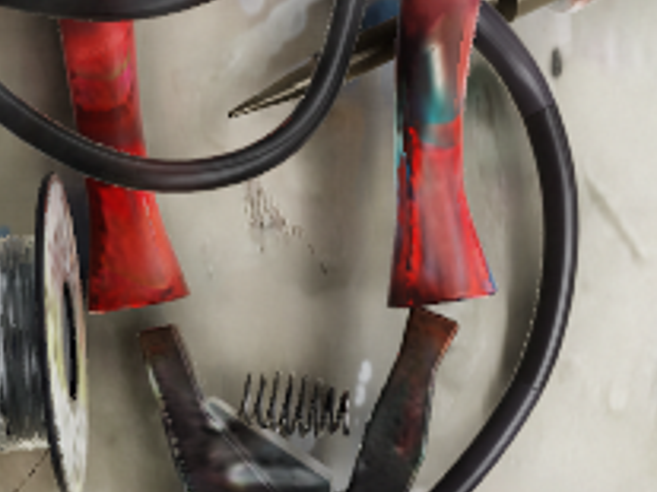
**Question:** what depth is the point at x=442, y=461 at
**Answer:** approximately 16.9 cm

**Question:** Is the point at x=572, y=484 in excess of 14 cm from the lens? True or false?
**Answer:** true

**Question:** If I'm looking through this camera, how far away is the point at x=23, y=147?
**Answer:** approximately 15.4 cm

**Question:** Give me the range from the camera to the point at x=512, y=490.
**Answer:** approximately 17.1 cm

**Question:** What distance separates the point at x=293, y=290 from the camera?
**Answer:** approximately 16.4 cm

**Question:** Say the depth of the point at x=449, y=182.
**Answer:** approximately 14.1 cm

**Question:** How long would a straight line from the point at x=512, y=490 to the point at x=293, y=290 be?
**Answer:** approximately 6.1 cm

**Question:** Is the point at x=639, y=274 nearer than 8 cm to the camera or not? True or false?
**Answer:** false

